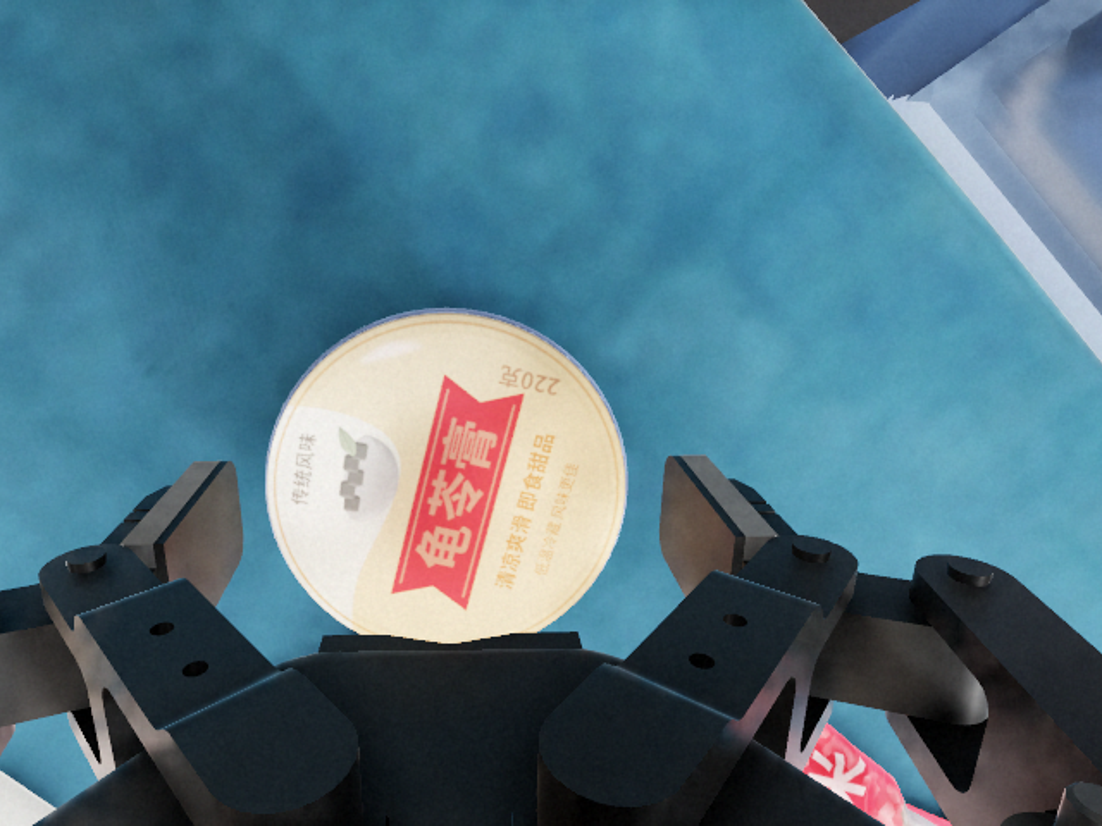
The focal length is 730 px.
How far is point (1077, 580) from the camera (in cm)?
21.5
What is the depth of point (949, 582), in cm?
9.5
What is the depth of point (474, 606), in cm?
16.1
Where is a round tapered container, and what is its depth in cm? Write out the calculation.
Position in the image: (398, 465)
Edge pixels: (265, 475), (626, 475)
Span in the image = 626 - 265 = 361 px
True span ≈ 7.6 cm
Distance from the camera = focal length · true span / span in the image = 730 · 7.6 / 361 = 15.4 cm
